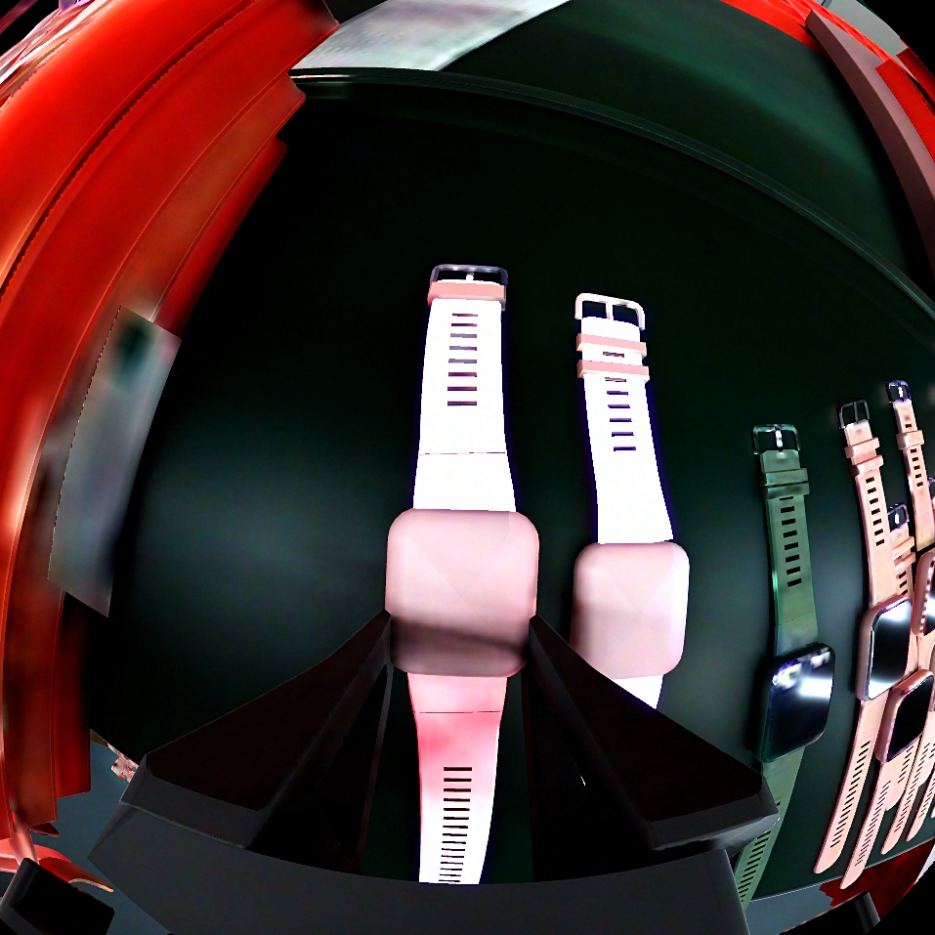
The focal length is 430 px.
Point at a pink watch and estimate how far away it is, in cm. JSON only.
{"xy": [458, 670], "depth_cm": 9.9}
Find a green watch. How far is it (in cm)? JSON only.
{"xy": [807, 680], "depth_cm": 10.6}
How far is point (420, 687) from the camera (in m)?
0.101
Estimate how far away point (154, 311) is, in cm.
11.2
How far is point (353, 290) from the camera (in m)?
0.145
